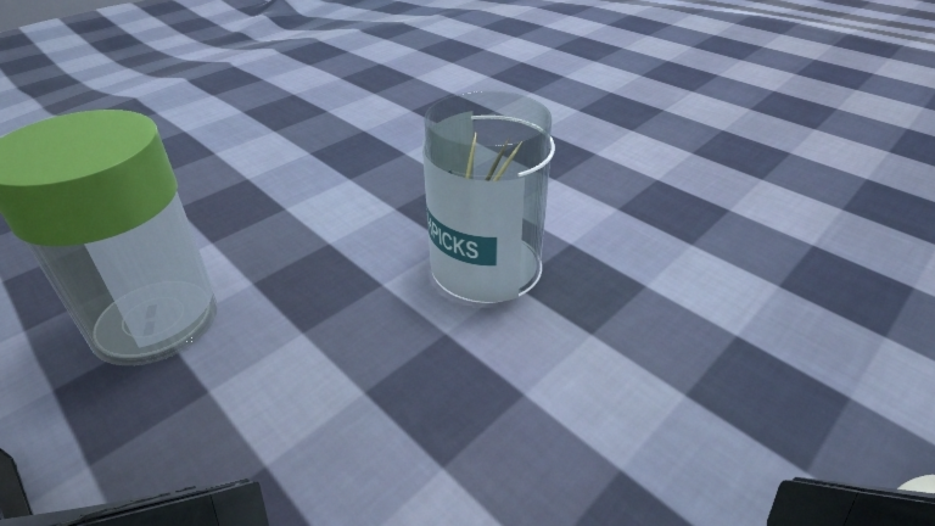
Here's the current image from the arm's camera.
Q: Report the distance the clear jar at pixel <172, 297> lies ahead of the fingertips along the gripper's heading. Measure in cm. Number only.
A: 10.8
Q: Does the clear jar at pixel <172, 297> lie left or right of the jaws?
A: left
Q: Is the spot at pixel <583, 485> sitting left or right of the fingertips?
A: right
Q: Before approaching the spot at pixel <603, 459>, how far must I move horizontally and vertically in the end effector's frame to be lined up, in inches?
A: 1.3 right; 2.4 down
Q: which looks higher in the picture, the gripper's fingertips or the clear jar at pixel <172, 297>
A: the clear jar at pixel <172, 297>
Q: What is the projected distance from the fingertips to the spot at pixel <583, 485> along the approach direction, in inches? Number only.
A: 2.3
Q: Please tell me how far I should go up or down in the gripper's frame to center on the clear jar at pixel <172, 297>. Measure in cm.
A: 2.9 down
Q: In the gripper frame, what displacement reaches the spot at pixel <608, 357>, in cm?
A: 4.3 right; 5.2 down; 10.6 forward
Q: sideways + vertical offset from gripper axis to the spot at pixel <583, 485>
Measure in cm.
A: 2.6 right; 6.4 down
